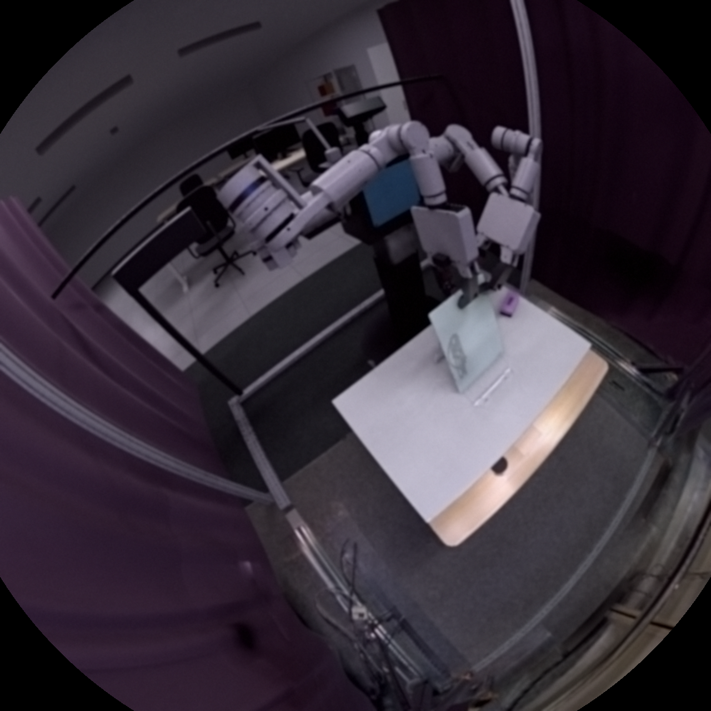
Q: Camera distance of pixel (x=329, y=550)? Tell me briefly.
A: The depth of pixel (x=329, y=550) is 121.2 cm.
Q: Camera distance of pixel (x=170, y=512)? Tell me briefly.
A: The depth of pixel (x=170, y=512) is 87.3 cm.
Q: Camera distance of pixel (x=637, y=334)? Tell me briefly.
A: The depth of pixel (x=637, y=334) is 123.8 cm.
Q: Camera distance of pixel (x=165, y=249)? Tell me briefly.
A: The depth of pixel (x=165, y=249) is 109.0 cm.
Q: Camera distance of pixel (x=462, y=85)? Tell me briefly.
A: The depth of pixel (x=462, y=85) is 114.0 cm.
